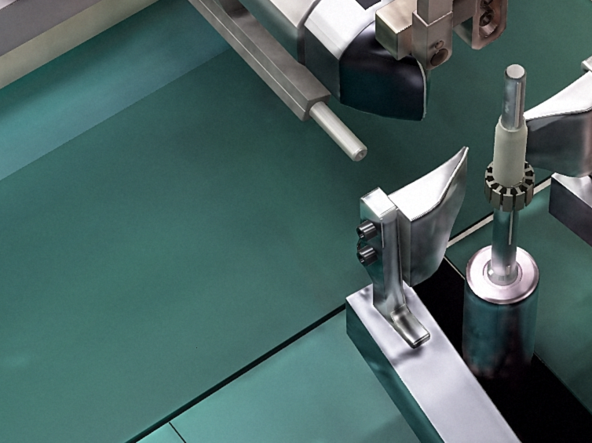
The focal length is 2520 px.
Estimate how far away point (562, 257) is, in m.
1.005
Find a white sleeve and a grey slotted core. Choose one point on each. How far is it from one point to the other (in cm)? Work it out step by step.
White sleeve: pixel (504, 161), depth ≈ 87.0 cm
Grey slotted core: pixel (504, 193), depth ≈ 88.5 cm
Offset in the image plane ≈ 1.1 cm
Depth offset = 88.5 - 87.0 = 1.5 cm
Straight-line distance = √(offset in the image plane² + depth offset²) = √(1.1² + 1.5²) = 1.9 cm
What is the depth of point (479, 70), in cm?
106.3
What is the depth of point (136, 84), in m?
1.059
